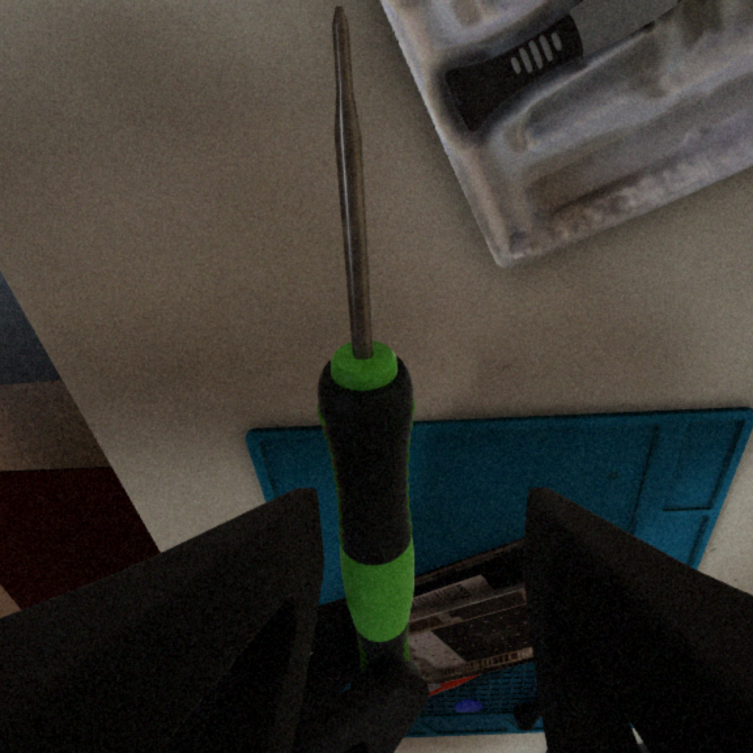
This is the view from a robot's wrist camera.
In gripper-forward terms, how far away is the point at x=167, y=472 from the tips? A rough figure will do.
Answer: 6 inches forward.
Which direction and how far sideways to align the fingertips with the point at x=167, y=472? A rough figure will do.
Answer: Roughly 5 inches left for the point at x=167, y=472.
